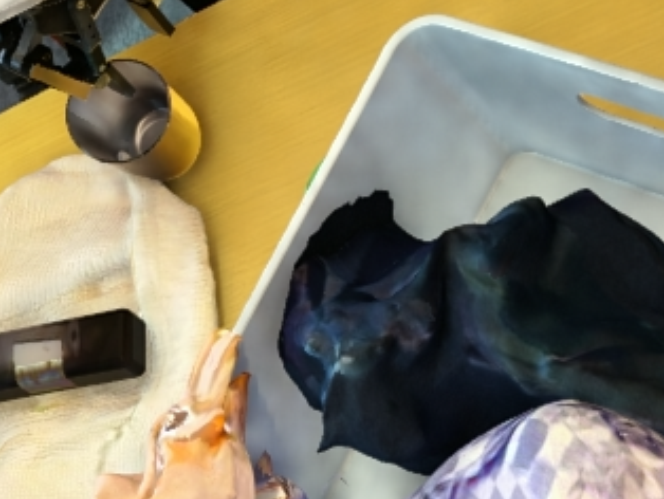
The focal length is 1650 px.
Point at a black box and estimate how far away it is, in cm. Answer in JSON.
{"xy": [26, 364], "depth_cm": 114.3}
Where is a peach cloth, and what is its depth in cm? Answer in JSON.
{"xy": [208, 489], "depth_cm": 89.8}
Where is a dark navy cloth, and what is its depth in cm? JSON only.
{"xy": [421, 335], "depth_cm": 85.7}
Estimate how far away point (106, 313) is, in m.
1.123
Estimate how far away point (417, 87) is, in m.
0.932
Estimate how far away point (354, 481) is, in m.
1.026
